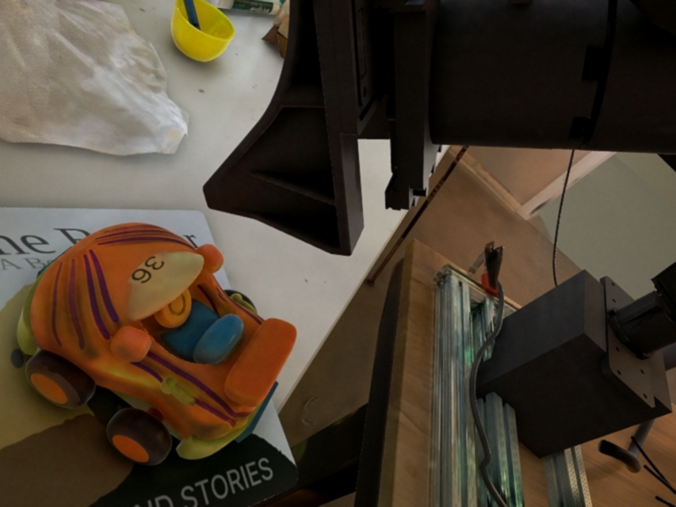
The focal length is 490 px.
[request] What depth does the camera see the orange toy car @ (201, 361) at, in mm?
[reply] 214
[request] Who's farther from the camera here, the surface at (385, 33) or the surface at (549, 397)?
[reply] surface at (549, 397)
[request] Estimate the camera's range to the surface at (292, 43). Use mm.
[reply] 149
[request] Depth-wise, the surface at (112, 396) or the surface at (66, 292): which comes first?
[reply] surface at (66, 292)
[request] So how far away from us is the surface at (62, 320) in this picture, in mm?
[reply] 192
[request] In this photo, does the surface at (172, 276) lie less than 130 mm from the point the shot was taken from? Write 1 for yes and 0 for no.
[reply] 0
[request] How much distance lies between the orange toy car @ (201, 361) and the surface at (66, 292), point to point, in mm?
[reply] 63
